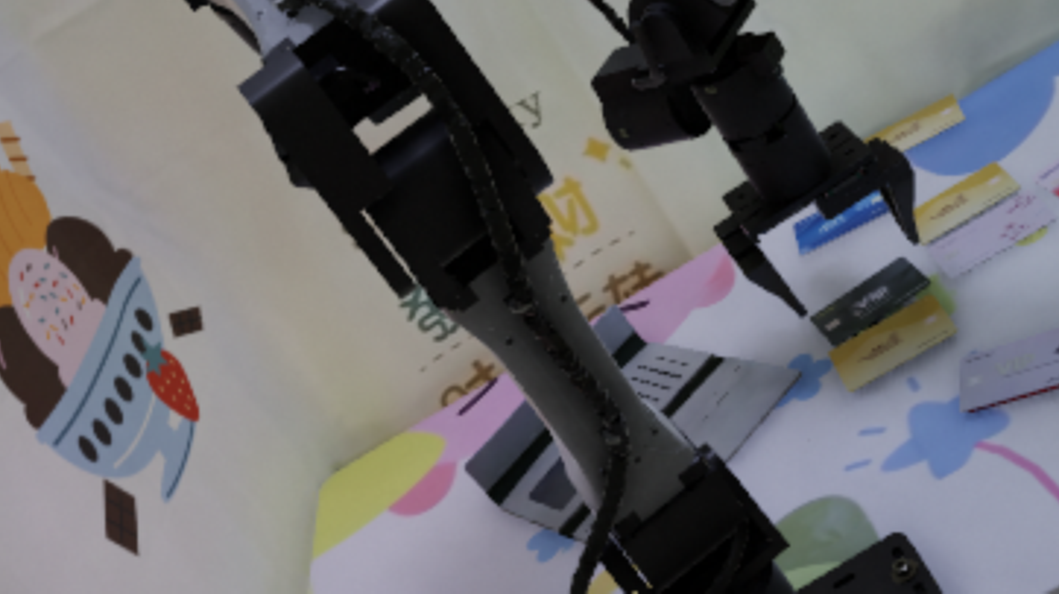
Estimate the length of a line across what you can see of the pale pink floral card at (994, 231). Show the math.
True size ~ 8.6 cm
Opposite edges: (939, 264), (1043, 203)
Size in the image = sqrt((1043 - 939)**2 + (264 - 203)**2) = 121 px
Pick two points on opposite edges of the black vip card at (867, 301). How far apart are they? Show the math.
True size ~ 8.6 cm
Opposite edges: (820, 333), (916, 269)
Size in the image = sqrt((916 - 820)**2 + (333 - 269)**2) = 115 px
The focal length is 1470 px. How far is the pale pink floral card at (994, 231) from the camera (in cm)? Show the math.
Depth = focal length * true size / size in the image = 1470 * 8.6 / 121 = 104.5 cm
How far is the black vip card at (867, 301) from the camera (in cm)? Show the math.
Depth = focal length * true size / size in the image = 1470 * 8.6 / 115 = 109.9 cm
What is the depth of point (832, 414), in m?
1.02
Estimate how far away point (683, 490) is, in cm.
78.8
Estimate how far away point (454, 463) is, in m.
1.27
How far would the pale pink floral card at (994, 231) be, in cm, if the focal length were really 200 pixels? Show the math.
Depth = focal length * true size / size in the image = 200 * 8.6 / 121 = 14.2 cm
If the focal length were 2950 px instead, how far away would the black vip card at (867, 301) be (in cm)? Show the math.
Depth = focal length * true size / size in the image = 2950 * 8.6 / 115 = 220.6 cm
